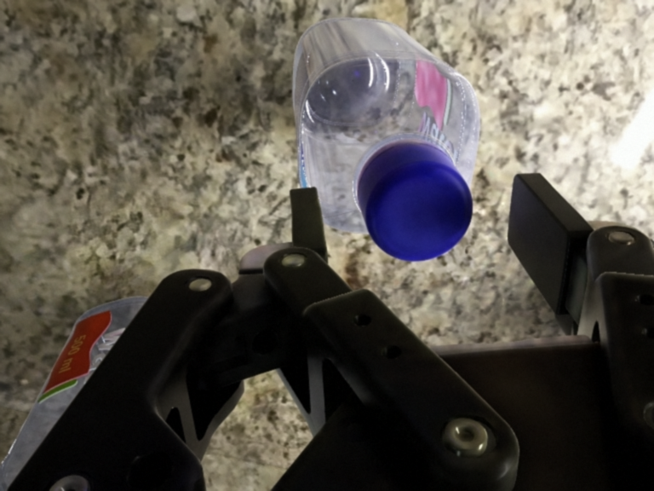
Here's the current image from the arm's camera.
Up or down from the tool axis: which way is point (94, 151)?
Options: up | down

down

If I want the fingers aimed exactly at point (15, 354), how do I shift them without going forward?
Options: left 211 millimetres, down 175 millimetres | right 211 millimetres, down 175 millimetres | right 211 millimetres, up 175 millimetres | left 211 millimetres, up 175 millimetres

left 211 millimetres, down 175 millimetres

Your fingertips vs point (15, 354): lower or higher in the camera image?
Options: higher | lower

higher

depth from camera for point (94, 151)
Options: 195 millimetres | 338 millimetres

338 millimetres

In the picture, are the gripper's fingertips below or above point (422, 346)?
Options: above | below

above

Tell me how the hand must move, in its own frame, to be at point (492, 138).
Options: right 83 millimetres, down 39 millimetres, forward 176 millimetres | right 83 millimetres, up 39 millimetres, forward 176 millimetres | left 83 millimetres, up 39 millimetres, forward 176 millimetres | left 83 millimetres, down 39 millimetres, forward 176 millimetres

right 83 millimetres, down 39 millimetres, forward 176 millimetres

